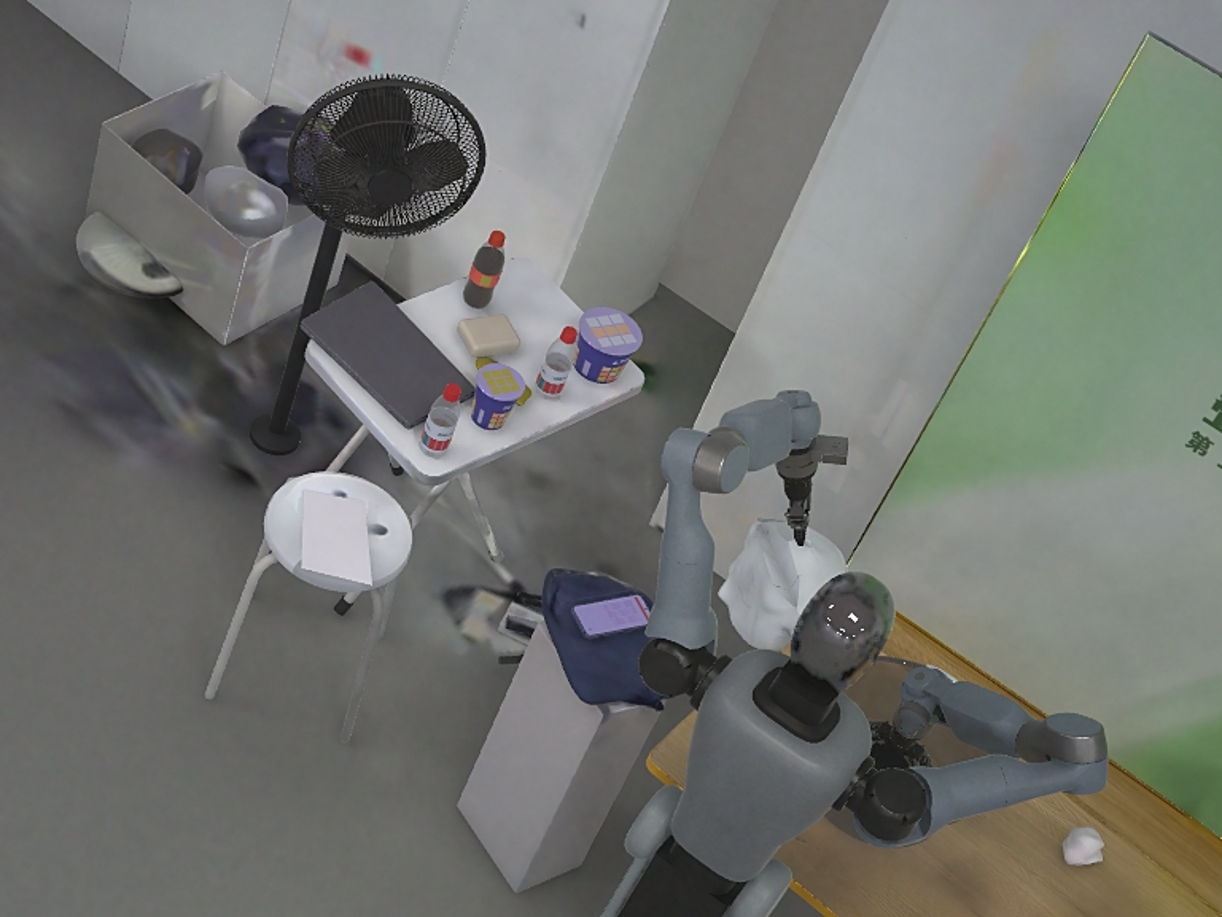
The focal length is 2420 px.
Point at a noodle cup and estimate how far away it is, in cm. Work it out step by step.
Pixel: (487, 401)
Endpoints: (493, 429), (502, 364)
Apparent size = sqrt((502 - 493)^2 + (429 - 364)^2) = 66 px
True size: about 13.1 cm
Distance = focal length * true size / apparent size = 2420 * 13.1 / 66 = 480.3 cm
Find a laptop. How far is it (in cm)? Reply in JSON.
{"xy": [376, 325], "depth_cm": 494.0}
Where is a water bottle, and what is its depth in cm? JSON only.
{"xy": [554, 366], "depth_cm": 490.3}
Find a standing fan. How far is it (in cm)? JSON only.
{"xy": [384, 110], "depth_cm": 488.7}
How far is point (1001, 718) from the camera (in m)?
4.06
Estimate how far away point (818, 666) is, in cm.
369.3
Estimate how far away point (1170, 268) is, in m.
4.11
